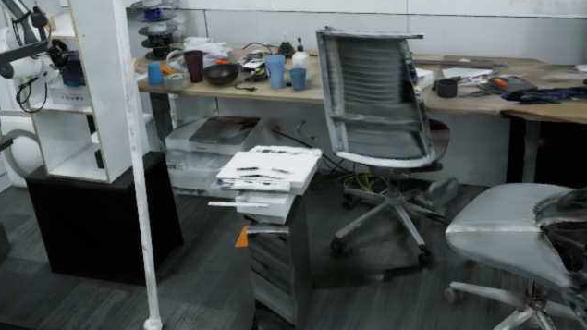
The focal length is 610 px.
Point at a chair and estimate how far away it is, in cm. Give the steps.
Pixel: (364, 128)
Opposite edges: (331, 151), (448, 143)
Span in the image = sqrt((448 - 331)^2 + (151 - 143)^2) = 117 px
Physical span ≈ 48.7 cm
Distance = focal length * physical span / span in the image = 610 * 48.7 / 117 = 253.9 cm
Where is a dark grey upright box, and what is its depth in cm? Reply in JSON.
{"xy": [273, 295], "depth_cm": 215.5}
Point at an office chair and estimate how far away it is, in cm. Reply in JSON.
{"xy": [571, 226], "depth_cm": 192.3}
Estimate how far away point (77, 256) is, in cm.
263.0
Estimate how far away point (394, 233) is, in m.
2.83
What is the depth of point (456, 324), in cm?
227.7
